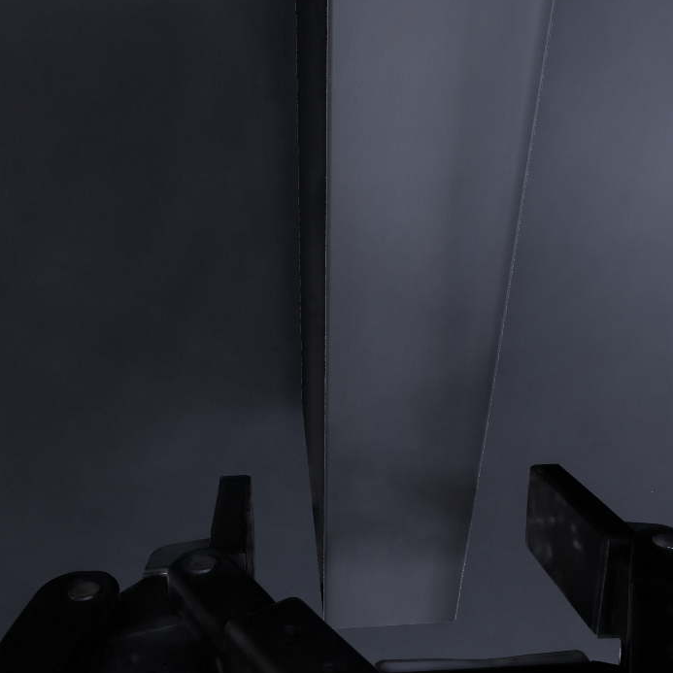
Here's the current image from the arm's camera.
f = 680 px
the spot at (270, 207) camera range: 21.3 centimetres
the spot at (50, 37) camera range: 18.3 centimetres
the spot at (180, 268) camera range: 22.0 centimetres
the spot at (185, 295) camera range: 22.5 centimetres
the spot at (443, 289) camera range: 12.4 centimetres
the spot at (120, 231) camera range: 21.2 centimetres
